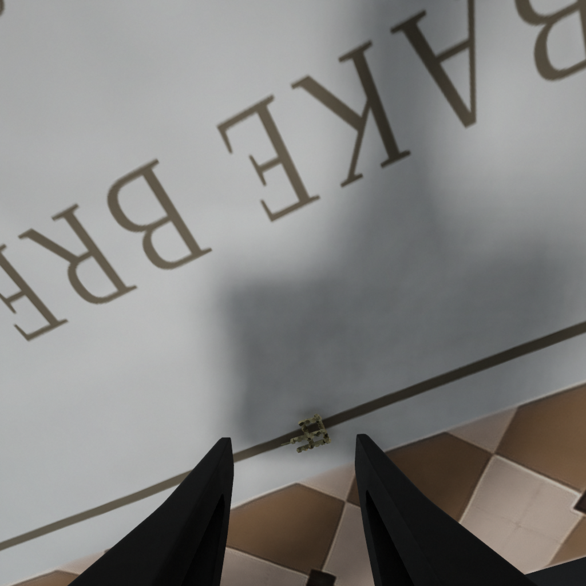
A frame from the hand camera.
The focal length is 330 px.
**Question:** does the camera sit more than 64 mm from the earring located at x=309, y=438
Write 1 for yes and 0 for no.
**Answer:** 1

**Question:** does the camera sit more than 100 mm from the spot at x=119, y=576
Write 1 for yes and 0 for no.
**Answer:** 0

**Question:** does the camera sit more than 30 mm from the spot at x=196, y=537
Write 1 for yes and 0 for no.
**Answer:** 1

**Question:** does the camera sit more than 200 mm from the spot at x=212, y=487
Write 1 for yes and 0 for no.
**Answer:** 0

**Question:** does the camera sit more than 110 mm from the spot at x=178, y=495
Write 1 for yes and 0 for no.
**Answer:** 0

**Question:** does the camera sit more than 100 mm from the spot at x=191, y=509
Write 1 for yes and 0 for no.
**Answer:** 0

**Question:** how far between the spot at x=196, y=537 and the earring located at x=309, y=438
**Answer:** 60 mm

